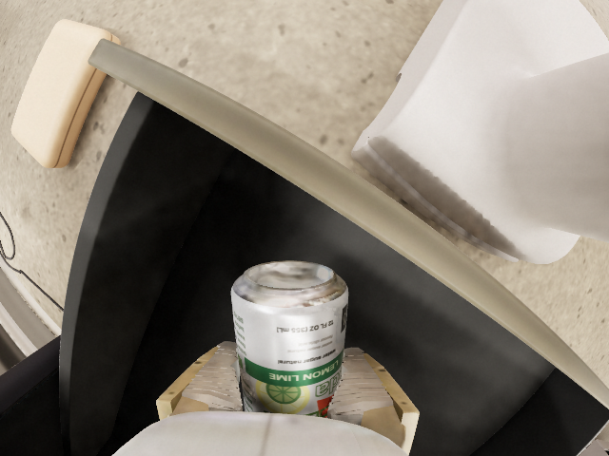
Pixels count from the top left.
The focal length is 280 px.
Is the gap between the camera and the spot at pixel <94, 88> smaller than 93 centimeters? Yes
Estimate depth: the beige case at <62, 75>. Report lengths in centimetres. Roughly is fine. 39
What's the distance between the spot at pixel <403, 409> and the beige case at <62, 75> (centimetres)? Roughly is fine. 78
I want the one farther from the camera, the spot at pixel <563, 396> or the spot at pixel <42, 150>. spot at pixel <42, 150>
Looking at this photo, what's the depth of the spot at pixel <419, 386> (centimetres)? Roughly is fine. 26
